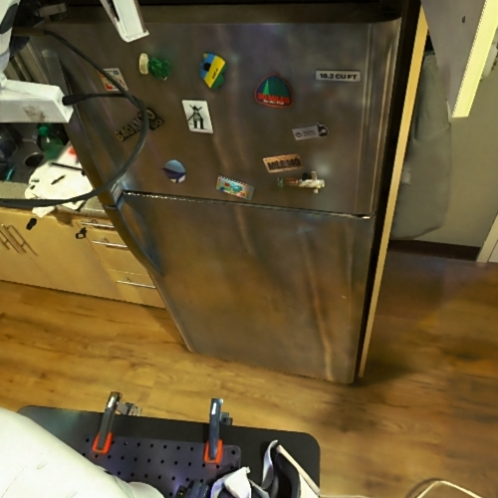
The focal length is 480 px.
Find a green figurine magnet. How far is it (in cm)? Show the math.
Position in the image: (158, 70)
Edges: (139, 64), (170, 72)
Apparent size = sqrt((170 - 139)^2 + (72 - 64)^2) = 32 px
Real size: about 6.0 cm
Depth = focal length * real size / apparent size = 480 * 6.0 / 32 = 90.0 cm
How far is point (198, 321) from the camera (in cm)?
191.8
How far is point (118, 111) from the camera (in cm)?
108.6
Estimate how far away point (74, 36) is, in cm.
95.0
